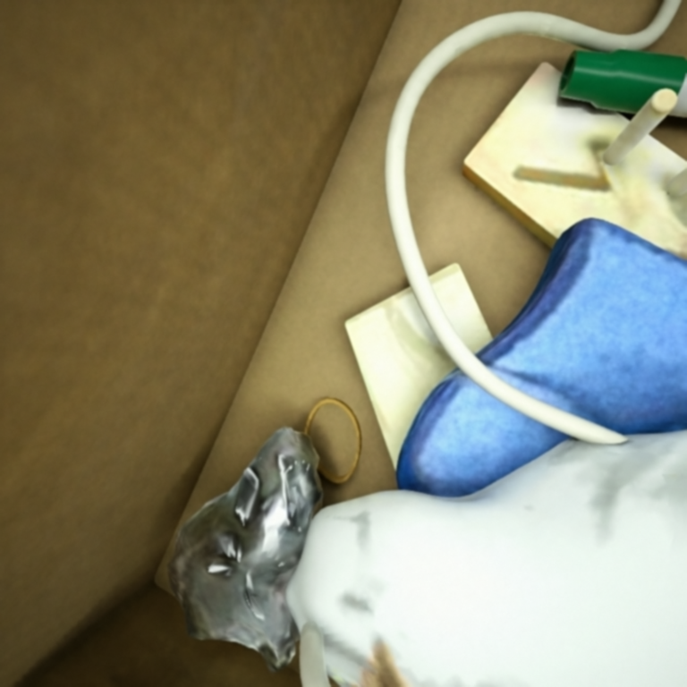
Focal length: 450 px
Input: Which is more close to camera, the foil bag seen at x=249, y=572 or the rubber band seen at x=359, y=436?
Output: The foil bag
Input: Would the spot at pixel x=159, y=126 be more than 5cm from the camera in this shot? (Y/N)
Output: Y
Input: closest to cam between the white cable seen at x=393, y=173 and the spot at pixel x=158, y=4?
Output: The spot at pixel x=158, y=4
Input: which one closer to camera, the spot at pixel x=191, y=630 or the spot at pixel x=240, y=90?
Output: The spot at pixel x=240, y=90
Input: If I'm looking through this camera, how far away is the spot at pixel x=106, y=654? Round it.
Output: About 17cm
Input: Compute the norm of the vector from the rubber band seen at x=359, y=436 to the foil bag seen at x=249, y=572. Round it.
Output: About 7cm
